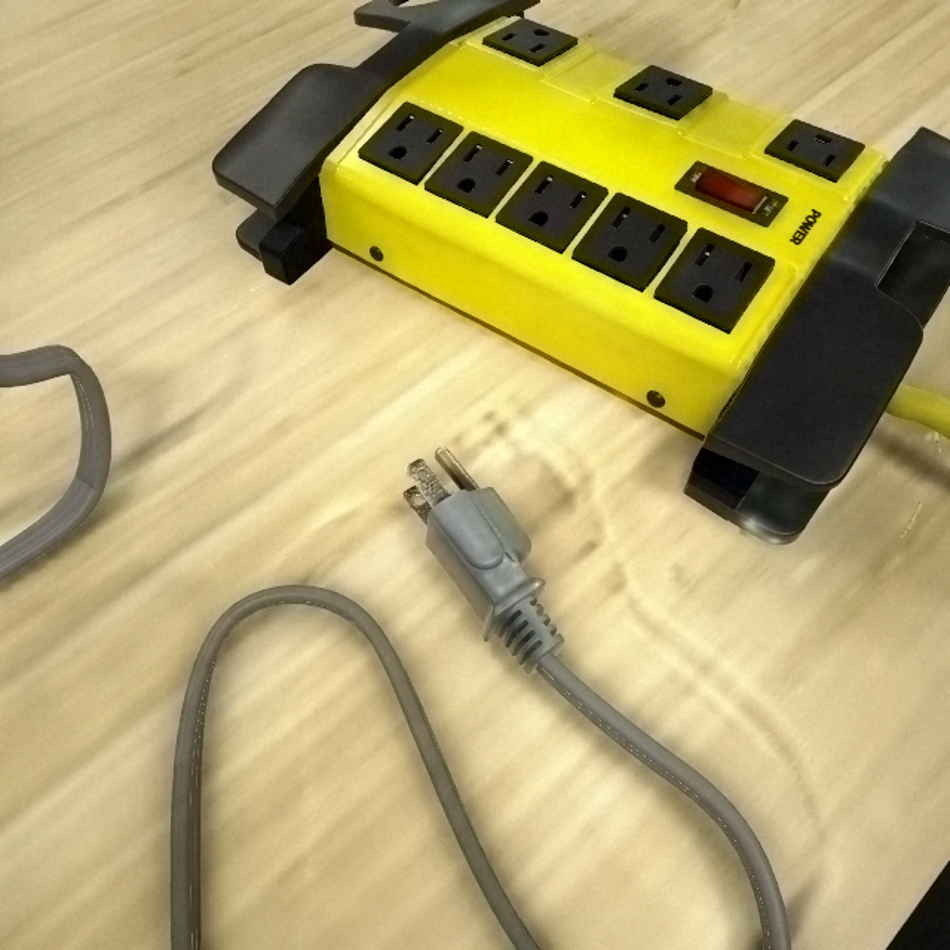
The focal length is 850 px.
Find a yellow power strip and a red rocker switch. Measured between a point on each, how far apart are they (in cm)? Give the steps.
Yellow power strip: pixel (564, 152), depth: about 28.2 cm
Red rocker switch: pixel (714, 183), depth: about 27.0 cm
Difference across the image: about 4.8 cm
Depth difference = 28.2 - 27.0 = 1.2 cm
Distance = sqrt(difference across the image^2 + depth difference^2) = sqrt(4.8^2 + 1.2^2) = 4.9 cm
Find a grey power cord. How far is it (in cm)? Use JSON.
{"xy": [192, 753], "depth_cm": 21.5}
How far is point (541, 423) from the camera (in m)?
0.277
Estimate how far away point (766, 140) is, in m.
0.286
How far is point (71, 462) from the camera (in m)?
0.273
